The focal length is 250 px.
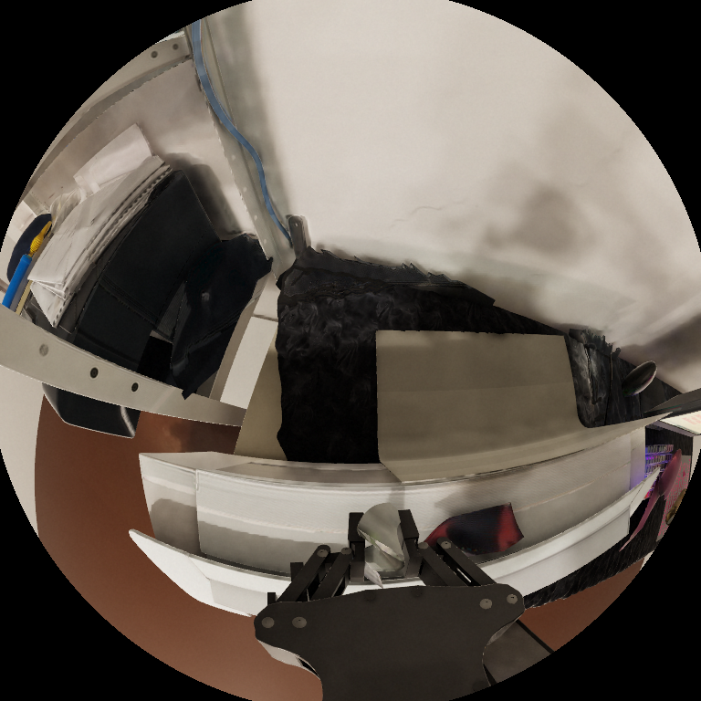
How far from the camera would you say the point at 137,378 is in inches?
6.66

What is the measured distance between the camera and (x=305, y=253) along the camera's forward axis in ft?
1.20

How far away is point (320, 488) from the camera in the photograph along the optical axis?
0.14 m

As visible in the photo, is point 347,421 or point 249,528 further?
point 347,421

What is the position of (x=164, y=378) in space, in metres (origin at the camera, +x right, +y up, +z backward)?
(-0.276, -0.041, -0.301)

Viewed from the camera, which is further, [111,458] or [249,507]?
[111,458]

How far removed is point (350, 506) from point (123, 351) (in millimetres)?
304

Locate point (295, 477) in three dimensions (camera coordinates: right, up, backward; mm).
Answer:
(-43, -100, -177)

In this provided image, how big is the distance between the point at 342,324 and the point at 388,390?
10.6 cm

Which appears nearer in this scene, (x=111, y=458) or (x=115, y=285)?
(x=115, y=285)

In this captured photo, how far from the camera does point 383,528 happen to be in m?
0.08

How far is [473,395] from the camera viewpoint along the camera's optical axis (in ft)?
1.01

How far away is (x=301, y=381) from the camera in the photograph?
31.3cm

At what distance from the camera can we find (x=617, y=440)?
136 millimetres

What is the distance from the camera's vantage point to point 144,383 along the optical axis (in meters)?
0.18

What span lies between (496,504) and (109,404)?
0.40 metres

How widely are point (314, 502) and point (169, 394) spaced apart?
0.640 ft
